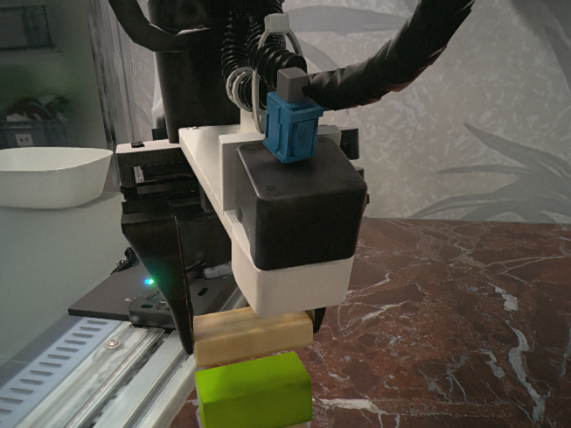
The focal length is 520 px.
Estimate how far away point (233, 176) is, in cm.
16.0
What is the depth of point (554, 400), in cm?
34.3
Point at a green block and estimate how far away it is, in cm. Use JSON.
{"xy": [262, 396], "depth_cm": 27.7}
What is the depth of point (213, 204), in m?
0.177
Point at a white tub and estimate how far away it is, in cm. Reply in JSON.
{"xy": [66, 169], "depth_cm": 75.6}
